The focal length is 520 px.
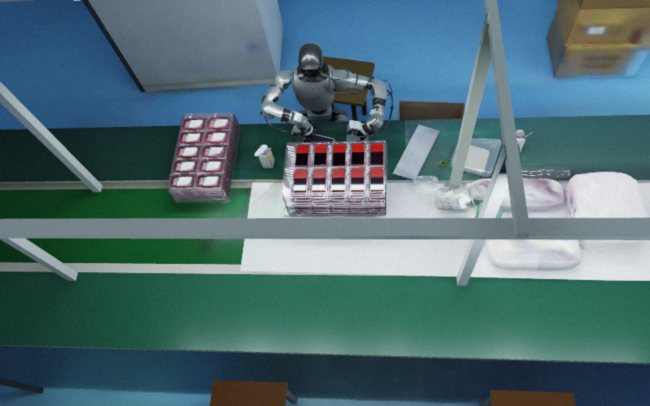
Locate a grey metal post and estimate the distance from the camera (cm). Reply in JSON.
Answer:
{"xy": [459, 156], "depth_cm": 224.9}

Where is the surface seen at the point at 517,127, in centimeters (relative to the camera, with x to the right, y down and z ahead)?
(97.7, -38.4, 264.0)

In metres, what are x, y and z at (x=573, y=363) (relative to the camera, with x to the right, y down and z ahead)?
(1.336, 0.862, 2.797)

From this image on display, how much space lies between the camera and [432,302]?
2.273 metres

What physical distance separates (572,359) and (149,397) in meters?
2.219

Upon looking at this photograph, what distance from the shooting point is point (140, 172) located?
275.5 cm

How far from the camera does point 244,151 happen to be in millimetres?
2748

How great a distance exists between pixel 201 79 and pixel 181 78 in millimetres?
143

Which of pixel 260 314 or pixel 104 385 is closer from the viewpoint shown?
pixel 260 314

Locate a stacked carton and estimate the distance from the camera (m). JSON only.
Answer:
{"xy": [583, 63], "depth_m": 3.521}

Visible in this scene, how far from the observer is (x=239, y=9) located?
329.9 cm

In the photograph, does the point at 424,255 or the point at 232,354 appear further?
the point at 232,354

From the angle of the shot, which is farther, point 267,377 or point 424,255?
point 267,377

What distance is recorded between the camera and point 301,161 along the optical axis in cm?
239.2

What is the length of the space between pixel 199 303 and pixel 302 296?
478mm

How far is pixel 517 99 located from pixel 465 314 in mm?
1980

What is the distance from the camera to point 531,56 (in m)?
3.786

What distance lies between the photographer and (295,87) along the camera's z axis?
2527 millimetres

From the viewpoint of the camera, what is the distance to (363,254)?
240.5 cm
